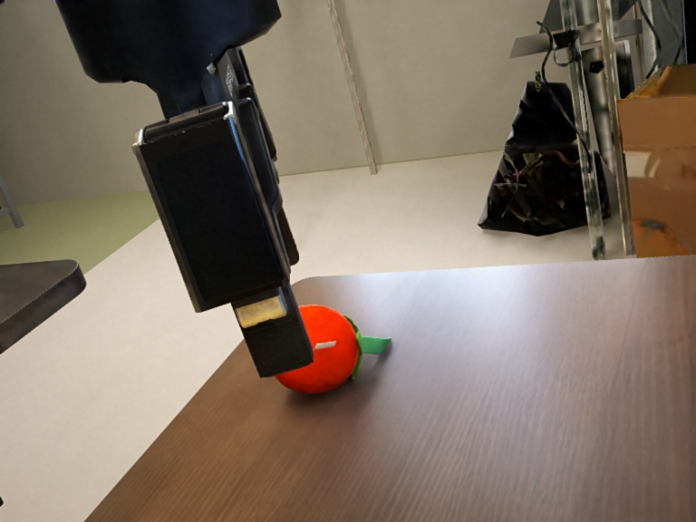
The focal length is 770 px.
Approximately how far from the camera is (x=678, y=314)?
0.428 m

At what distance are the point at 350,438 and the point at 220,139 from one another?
0.721ft

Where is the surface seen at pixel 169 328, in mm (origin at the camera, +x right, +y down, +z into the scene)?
(-525, 198, 2262)

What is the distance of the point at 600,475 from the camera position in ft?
1.089

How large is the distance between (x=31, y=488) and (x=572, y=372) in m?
1.592

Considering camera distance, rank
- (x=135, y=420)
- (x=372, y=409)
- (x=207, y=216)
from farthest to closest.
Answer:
(x=135, y=420) → (x=372, y=409) → (x=207, y=216)

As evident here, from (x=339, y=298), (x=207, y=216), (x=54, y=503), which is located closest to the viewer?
(x=207, y=216)

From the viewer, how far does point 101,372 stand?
2.119 m

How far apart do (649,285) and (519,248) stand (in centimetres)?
171.8

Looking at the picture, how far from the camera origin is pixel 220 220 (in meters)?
0.232

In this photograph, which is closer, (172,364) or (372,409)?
(372,409)

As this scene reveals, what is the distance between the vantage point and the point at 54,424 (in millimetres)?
1924

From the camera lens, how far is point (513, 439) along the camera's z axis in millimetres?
367

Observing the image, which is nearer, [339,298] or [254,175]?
[254,175]

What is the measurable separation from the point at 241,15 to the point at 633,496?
9.51 inches

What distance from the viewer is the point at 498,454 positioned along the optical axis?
0.360m

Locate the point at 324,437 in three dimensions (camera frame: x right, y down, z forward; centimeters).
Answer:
(-1.2, 9.3, 40.6)

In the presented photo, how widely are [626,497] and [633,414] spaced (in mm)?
55

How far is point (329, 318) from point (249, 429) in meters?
0.076

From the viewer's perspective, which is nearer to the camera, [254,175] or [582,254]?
[254,175]

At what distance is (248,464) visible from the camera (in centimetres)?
40.1

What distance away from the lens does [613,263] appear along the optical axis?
499mm

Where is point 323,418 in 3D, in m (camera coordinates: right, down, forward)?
(-0.014, 0.086, 0.422)
